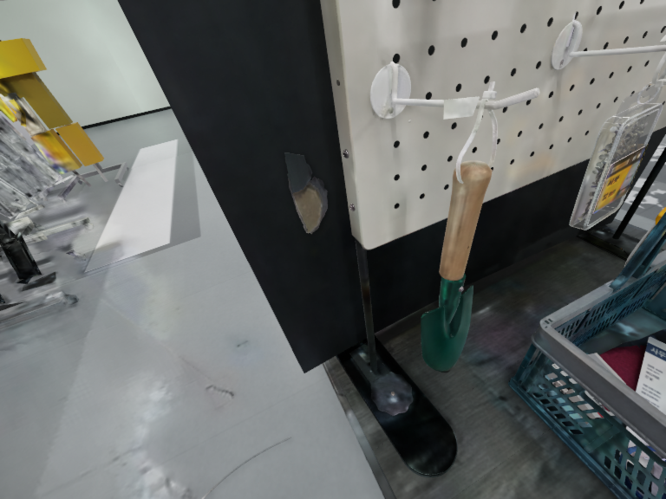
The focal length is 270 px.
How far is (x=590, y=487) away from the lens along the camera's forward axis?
0.309 m

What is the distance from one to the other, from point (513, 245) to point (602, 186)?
0.314 m

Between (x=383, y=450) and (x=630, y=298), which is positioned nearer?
(x=383, y=450)

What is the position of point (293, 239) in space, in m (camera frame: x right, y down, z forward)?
(-0.043, -0.011, 0.297)

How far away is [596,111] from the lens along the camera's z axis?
0.999ft

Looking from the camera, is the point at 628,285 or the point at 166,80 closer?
the point at 166,80

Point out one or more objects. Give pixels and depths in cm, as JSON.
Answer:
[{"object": "blue basket", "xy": [616, 307], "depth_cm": 38.5}, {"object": "trowel", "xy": [448, 347], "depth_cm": 25.5}, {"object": "clear plastic pack", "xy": [615, 181], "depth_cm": 24.1}]

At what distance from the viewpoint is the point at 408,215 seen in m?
0.272

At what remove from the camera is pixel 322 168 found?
0.269 meters

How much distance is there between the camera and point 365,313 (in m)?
0.352

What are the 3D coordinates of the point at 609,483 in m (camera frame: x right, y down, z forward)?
(0.307, 0.261, 0.304)

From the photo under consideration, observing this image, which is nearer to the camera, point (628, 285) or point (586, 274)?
point (628, 285)

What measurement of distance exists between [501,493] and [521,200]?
0.406 meters

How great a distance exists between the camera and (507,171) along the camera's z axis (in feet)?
0.976

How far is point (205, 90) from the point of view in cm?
19.5

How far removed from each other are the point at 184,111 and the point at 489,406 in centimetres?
49.5

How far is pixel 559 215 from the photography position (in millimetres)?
528

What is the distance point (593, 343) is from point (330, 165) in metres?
0.493
